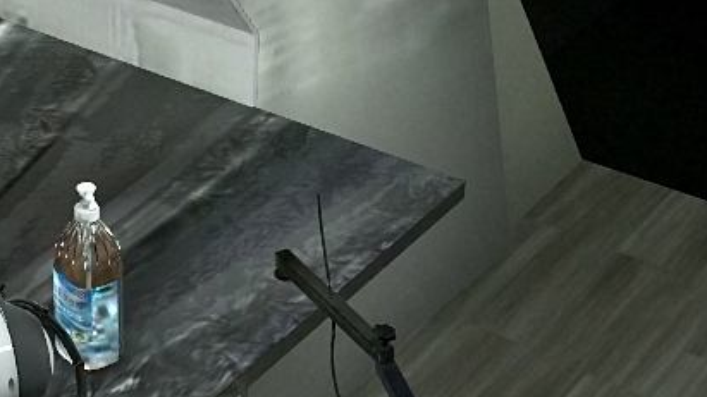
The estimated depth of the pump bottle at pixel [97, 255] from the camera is 2.52 metres.
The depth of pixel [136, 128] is 3.29 metres.
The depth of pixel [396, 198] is 3.12 metres.
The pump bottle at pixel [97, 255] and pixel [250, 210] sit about 0.57 metres from each other.
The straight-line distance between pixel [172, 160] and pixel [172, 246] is 0.30 metres.
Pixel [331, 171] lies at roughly 3.19 metres from the camera.
